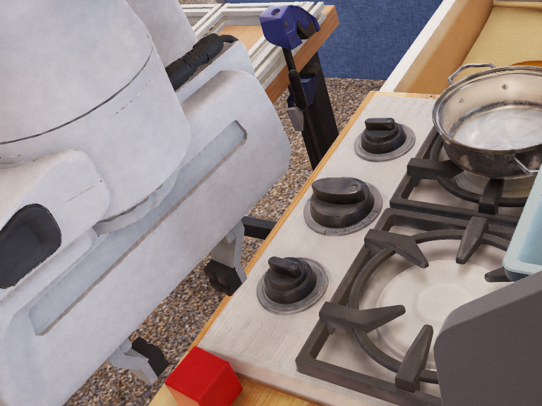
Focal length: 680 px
[request] Find the distance between the spot at pixel 475,37 and the camera.
[reply] 81.5 cm.
[request] Find the distance between the metal pot near 489,132 and the camera.
[reply] 48.4 cm.
[request] Find the distance between the stove knob near 293,288 and the camera.
[reply] 43.4 cm.
[request] Find the distance between the red cube near 214,385 and the camera.
[reply] 38.9 cm.
[request] Find the distance between the spot at pixel 376,259 and the camera.
[reply] 42.8 cm.
